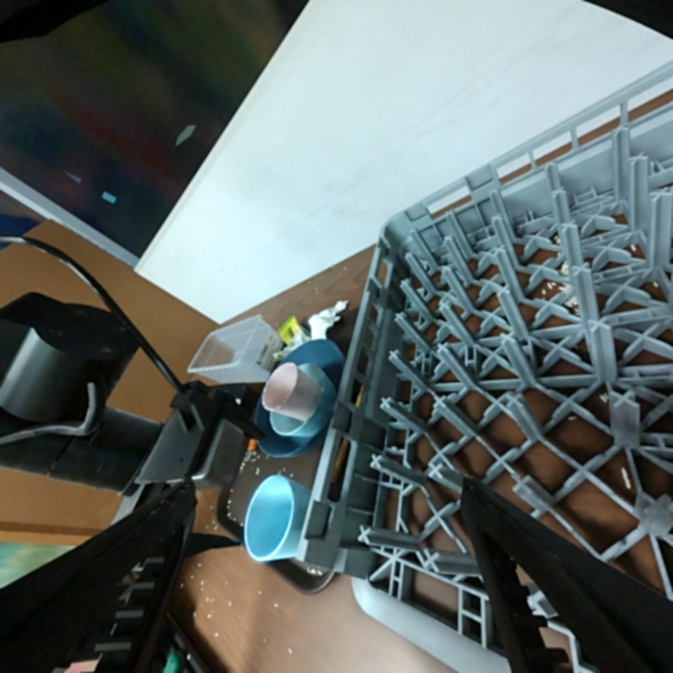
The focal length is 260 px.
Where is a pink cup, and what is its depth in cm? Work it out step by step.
Position in the image: (292, 399)
Opposite edges: (285, 414), (300, 369)
Size in the image = sqrt((300 - 285)^2 + (414 - 369)^2) = 47 px
Actual size: about 6.9 cm
Depth = focal length * actual size / size in the image = 260 * 6.9 / 47 = 38.2 cm
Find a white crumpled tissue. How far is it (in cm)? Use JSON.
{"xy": [316, 324], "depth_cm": 52.4}
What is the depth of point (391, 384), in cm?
35.0
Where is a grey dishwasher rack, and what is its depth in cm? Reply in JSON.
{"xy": [592, 165], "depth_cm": 30.9}
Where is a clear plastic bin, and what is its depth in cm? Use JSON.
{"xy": [242, 357], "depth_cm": 54.4}
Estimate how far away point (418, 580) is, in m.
0.242
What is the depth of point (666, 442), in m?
0.187
